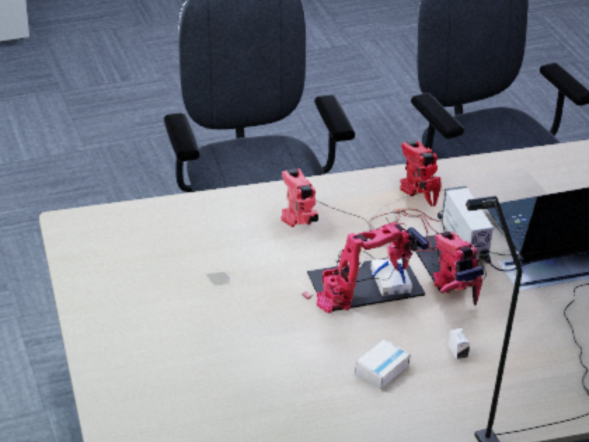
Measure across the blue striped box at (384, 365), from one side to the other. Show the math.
Actual span ≈ 10.4 cm
Edge pixels: (371, 349), (394, 377)
Span in the image = √((394 − 371)² + (377 − 349)²) = 36 px
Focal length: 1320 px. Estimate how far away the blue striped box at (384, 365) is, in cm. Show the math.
Depth = focal length × actual span ÷ span in the image = 1320 × 10.4 ÷ 36 = 381.3 cm
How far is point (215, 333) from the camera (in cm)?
387.6
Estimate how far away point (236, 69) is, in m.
4.905
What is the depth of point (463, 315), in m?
3.959
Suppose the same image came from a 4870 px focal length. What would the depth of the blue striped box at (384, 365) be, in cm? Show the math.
Depth = focal length × actual span ÷ span in the image = 4870 × 10.4 ÷ 36 = 1406.9 cm
